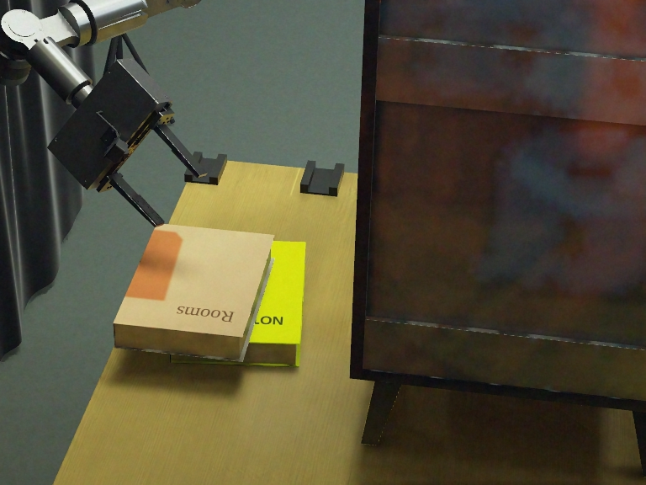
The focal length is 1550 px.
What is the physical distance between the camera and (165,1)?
228.3cm

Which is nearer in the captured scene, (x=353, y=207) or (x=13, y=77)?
(x=13, y=77)

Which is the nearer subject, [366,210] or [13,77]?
[366,210]

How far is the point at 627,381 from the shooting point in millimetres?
1790

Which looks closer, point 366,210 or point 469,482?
point 366,210

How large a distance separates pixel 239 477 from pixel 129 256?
1.77 metres

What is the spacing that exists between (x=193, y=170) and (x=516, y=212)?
0.51 meters

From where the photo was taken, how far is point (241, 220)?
92.42 inches

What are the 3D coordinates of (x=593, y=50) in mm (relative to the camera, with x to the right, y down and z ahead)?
(276, -196, 1576)

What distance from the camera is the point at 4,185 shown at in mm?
3102

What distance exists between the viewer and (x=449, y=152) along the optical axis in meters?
1.67

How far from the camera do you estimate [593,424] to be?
1.97 m

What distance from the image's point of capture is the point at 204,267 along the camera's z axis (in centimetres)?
209.9

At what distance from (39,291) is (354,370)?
5.779 feet

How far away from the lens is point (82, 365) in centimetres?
325.1

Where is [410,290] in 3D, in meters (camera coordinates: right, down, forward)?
(0.101, 0.055, 1.774)

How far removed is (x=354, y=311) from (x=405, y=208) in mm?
152

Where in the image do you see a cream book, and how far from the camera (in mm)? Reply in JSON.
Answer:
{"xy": [186, 287], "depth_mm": 2059}
